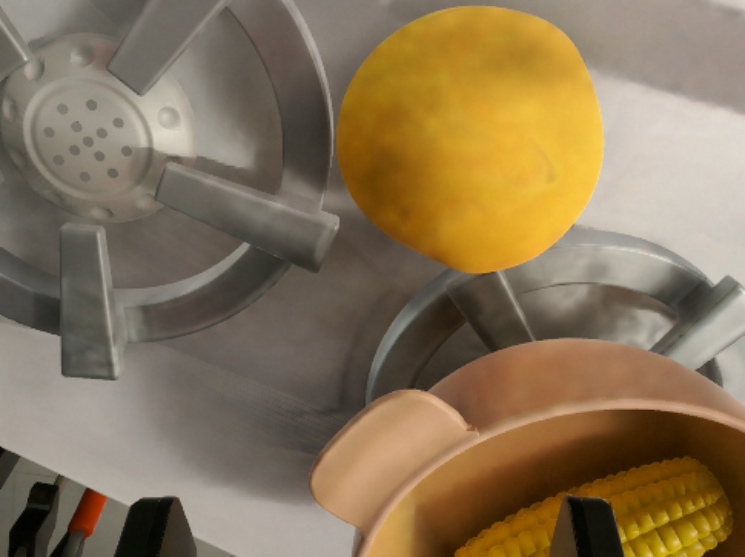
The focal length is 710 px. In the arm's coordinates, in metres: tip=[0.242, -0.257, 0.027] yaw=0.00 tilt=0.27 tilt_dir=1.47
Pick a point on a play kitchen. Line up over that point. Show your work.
Play kitchen: pixel (123, 102)
Going straight down, the gripper lands at: (373, 229)
Offset right in the picture ≈ -0.066 m
Offset up in the picture ≈ 0.042 m
Picture right, in the arm's axes = (cos(yaw), sin(yaw)) = (cos(0.00), sin(0.00)) = (1.000, 0.000)
Picture up, in the arm's axes = (-sin(yaw), cos(yaw)) = (0.000, 1.000)
Move = offset right * picture right + offset up * picture up = -0.066 * (1.000, 0.000) + 0.042 * (0.000, 1.000) = (-0.066, 0.042) m
Goal = tip + move = (0.242, -0.257) + (-0.066, 0.042) = (0.176, -0.215) m
Length of the move = sqrt((-0.066)^2 + 0.042^2) = 0.078 m
Lined up before the move (within 0.02 m)? 0.078 >= 0.02, so no
